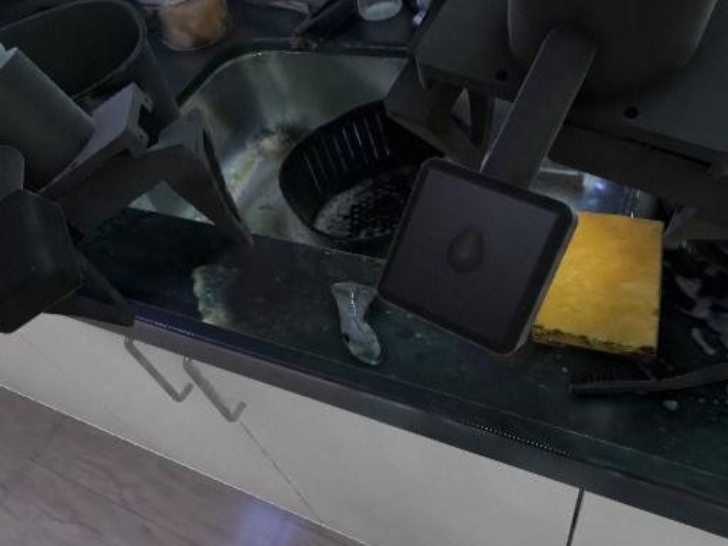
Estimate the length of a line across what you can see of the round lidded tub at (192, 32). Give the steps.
Real size ≈ 9.1 cm
Edge pixels: (161, 30), (227, 6)
Size in the image = √((227 − 161)² + (30 − 6)²) = 70 px
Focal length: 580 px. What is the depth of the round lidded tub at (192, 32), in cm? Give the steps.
Depth = focal length × real size / size in the image = 580 × 9.1 / 70 = 75.4 cm
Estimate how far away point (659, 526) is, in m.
0.466
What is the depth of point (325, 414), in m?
0.597
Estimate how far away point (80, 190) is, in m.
0.274
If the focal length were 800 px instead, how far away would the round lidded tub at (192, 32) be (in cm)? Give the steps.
Depth = focal length × real size / size in the image = 800 × 9.1 / 70 = 104.0 cm
